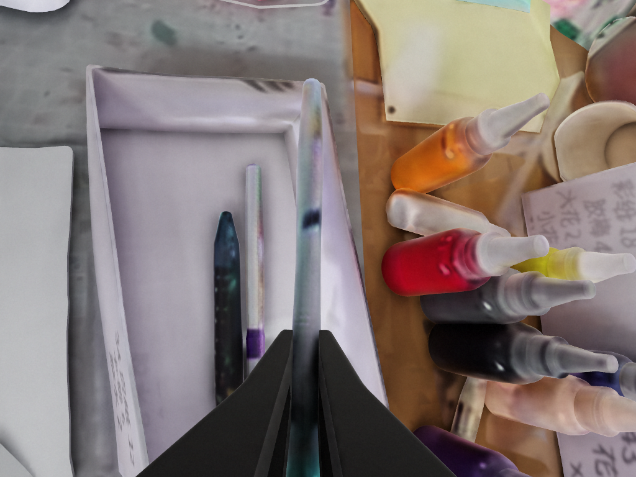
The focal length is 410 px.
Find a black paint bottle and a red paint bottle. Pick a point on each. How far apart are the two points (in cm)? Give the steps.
Black paint bottle: pixel (468, 345), depth ≈ 23.1 cm
Red paint bottle: pixel (404, 272), depth ≈ 24.0 cm
Difference in the image plane ≈ 5.3 cm
Depth difference = 24.0 − 23.1 = 0.9 cm
Total distance = √(difference in the image plane² + depth difference²) = √(5.3² + 0.9²) = 5.4 cm
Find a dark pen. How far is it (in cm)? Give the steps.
Position in the image: (222, 243)
Edge pixels: (213, 309), (241, 308)
Span in the image = √((241 − 213)² + (309 − 308)²) = 28 px
True span ≈ 1.4 cm
Distance from the camera = focal length × true span ÷ span in the image = 410 × 1.4 ÷ 28 = 20.5 cm
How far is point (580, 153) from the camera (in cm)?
35.7
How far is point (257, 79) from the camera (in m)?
0.186
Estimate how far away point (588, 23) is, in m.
0.387
